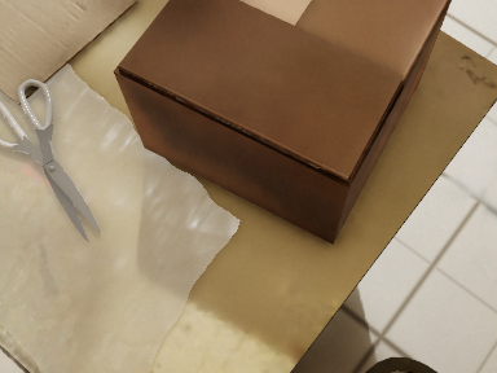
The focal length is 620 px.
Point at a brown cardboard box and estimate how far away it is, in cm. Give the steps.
Pixel: (255, 65)
Edge pixels: (164, 5), (397, 125)
Apparent size = √((397 − 164)² + (125 − 5)²) = 262 px
Physical size ≈ 24.6 cm
Distance = focal length × physical size / apparent size = 620 × 24.6 / 262 = 58.2 cm
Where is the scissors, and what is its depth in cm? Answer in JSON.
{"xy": [62, 188], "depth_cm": 66.6}
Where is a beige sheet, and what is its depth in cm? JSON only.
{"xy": [78, 281], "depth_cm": 63.4}
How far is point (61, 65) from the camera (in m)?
0.73
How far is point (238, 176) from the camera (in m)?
0.63
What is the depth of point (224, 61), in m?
0.56
